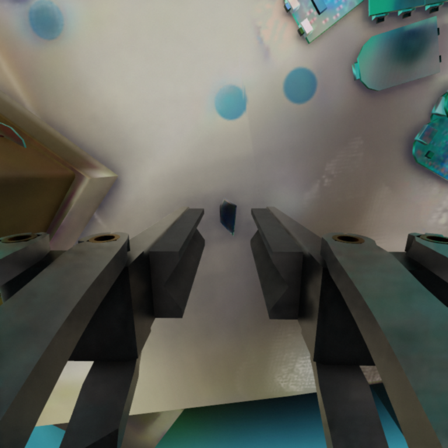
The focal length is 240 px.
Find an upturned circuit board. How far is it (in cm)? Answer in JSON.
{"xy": [403, 56], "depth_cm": 11.4}
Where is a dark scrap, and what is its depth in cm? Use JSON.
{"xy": [224, 220], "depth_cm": 13.4}
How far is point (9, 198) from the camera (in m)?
0.08
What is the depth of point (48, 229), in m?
0.11
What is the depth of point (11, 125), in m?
0.10
